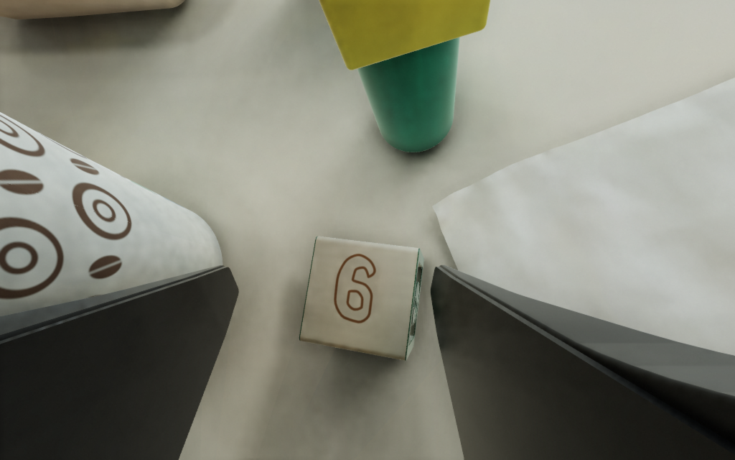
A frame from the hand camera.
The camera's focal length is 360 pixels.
Operator: Give the depth of the number block at 385,305 relative to the camera.
Robot: 3.8 inches
Operator: how much behind the spot at pixel 60,291 is the spot at pixel 558,55
Robot: 2.2 inches
Operator: How far away does the spot at pixel 534,226 sit from the point where this was shot?
Robot: 4.7 inches
Operator: Nearer to camera: the spot at pixel 469,315, or the spot at pixel 352,93?
Robot: The spot at pixel 469,315
Operator: Under 6 inches from the camera, the spot at pixel 362,30?
Robot: Yes
Operator: What's the camera depth reading for the spot at pixel 189,191?
Robot: 5.9 inches
Operator: Between the number block at 385,305 and the spot at pixel 189,191, what's the distance?
Robot: 4.1 inches
Operator: Calculate the distance from the spot at pixel 558,55 to the spot at pixel 469,315.
Robot: 4.4 inches
